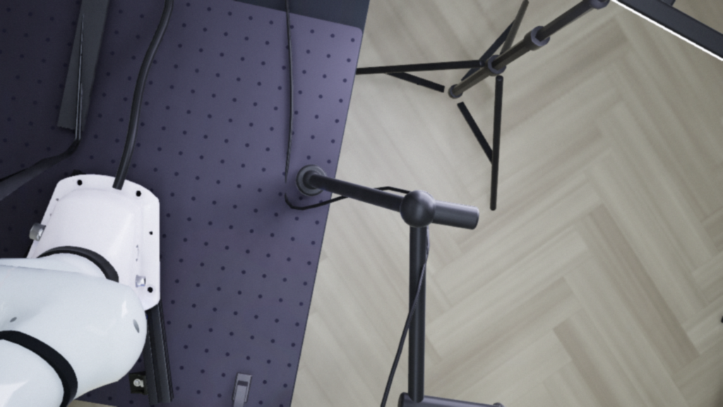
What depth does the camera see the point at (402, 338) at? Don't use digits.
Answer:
Eight hundred fifty-seven millimetres.
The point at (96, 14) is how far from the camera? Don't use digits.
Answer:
One thousand one hundred forty-four millimetres.
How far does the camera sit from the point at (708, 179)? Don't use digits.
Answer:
Two thousand fifty-seven millimetres.
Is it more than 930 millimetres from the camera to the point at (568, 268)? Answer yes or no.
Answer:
Yes.
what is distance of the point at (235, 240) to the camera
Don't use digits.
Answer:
One thousand one hundred seventy-two millimetres.
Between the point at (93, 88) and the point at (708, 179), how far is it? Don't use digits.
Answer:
One thousand five hundred forty-eight millimetres.
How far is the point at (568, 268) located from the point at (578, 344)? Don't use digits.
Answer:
One hundred ninety millimetres.
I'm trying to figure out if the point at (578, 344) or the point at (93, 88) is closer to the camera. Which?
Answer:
The point at (93, 88).
